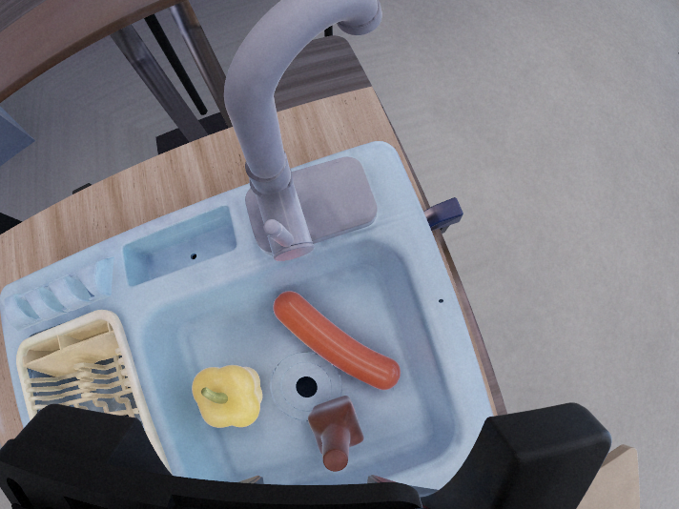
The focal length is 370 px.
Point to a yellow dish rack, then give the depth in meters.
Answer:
[42,349], 0.258 meters

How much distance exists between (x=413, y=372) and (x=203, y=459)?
189 mm

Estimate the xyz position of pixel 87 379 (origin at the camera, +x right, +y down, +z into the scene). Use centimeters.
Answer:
(-21.8, 10.8, 25.9)

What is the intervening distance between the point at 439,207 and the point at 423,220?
49 millimetres

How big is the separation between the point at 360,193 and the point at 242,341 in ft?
0.514

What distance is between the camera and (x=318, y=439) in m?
0.242

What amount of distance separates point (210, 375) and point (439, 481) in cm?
18.1

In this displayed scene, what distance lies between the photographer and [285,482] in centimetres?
27.6

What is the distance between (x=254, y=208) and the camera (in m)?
0.255

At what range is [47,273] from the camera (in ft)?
0.841

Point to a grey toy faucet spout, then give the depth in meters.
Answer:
(267,154), 0.171 meters

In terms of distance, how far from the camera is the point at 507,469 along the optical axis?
4.2cm

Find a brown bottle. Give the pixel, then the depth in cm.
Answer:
(331, 431), 21.9 cm

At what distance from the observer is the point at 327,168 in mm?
262

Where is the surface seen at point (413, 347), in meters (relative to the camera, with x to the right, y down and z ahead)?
(0.058, 0.073, 0.284)

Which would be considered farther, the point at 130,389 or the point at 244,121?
the point at 130,389

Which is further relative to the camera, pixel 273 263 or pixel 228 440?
pixel 228 440

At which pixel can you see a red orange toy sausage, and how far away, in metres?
(362, 359), 0.273 metres

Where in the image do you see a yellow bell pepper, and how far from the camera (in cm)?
(233, 401), 23.8 cm

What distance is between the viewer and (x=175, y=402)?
0.852 feet

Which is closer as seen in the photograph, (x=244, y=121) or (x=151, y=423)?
(x=244, y=121)

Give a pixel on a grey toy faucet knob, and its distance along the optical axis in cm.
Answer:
(296, 251), 21.2 cm

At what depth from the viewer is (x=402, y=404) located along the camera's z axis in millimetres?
292
